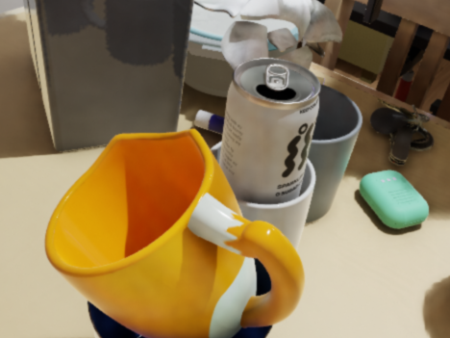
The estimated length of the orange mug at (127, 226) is 111 mm.
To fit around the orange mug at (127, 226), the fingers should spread 76 mm.
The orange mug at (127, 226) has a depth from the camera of 307 mm.
